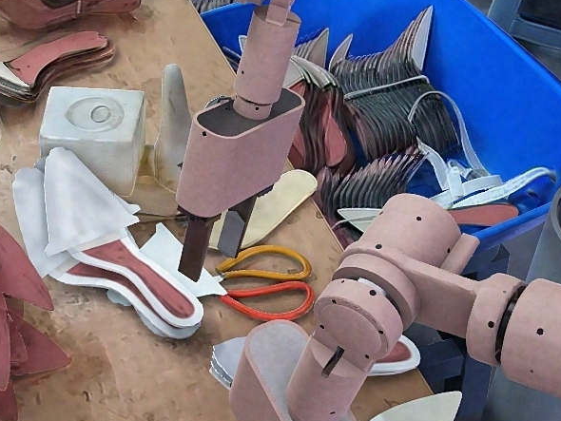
Which has the larger distance to the camera, the covered insole at x=100, y=239 or the point at x=465, y=151?
point at x=465, y=151
3 metres: is the point at x=156, y=204 farther than that from the camera?
No.
the depth at the point at x=184, y=112 in meters? Number only.
1.39
which one is more distant the point at x=251, y=152 or the point at x=108, y=197
point at x=108, y=197
How far into the scene is the point at x=548, y=156, counting from the camera in meters? Number only.
1.85
What's the depth of the point at x=14, y=73 in this frame in meters? Number only.
1.59
Can you estimate how far the point at x=465, y=151 is from the covered insole at x=100, y=239 in meters? Number only.
0.75
In three-dimensional space, how far apart are the point at x=548, y=156 and the point at x=14, y=73 in meters? Number only.
0.82
